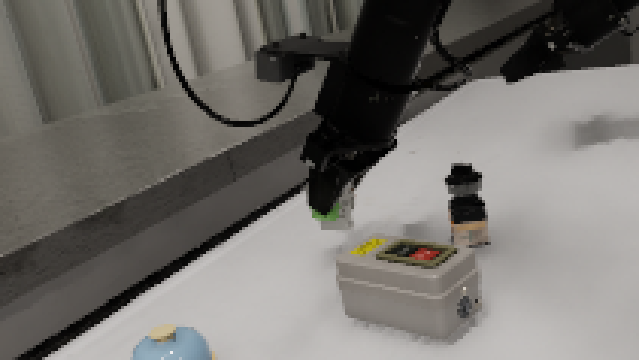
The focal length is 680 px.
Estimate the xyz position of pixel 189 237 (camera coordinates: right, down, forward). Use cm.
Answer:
(-13.7, 6.3, 72.0)

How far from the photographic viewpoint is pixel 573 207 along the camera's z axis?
655mm

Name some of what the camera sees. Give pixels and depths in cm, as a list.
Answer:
- grey switch box (452, 273): 45.7 cm
- black rotary knob switch (461, 204): 59.5 cm

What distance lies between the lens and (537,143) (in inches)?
34.78

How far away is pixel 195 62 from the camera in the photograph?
5.341ft

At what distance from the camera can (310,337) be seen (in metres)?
0.504

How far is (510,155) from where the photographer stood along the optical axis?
855 millimetres

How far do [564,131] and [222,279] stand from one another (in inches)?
20.49

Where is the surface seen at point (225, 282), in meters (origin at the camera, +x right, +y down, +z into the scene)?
(-0.088, 0.098, 0.635)

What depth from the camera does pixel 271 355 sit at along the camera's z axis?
0.489m

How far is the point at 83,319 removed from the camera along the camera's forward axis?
61.9 centimetres

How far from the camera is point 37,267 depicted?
54.3 cm
